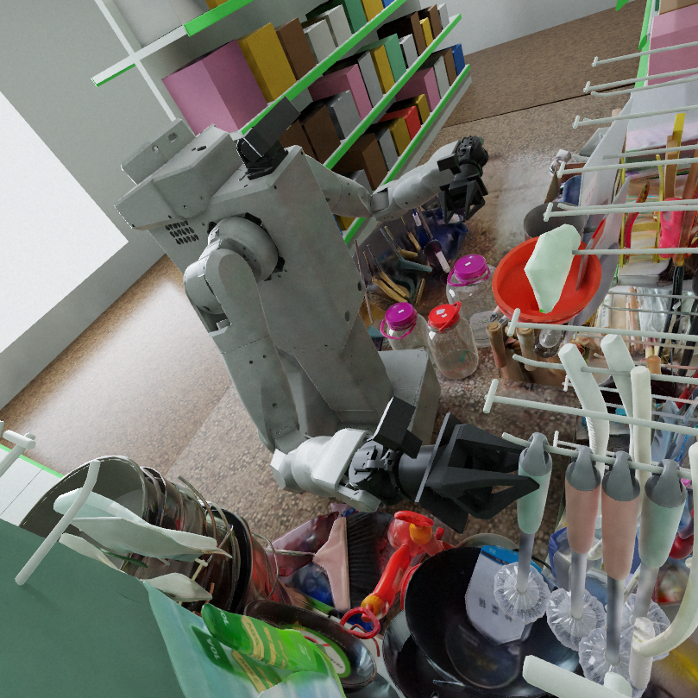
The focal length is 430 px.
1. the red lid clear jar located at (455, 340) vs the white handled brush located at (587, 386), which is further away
The red lid clear jar
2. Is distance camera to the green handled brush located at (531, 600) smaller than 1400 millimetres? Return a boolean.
True
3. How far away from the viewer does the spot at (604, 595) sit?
About 870 millimetres
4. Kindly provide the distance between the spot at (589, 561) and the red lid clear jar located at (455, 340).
About 1035 millimetres
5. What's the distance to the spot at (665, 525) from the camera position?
About 326 millimetres
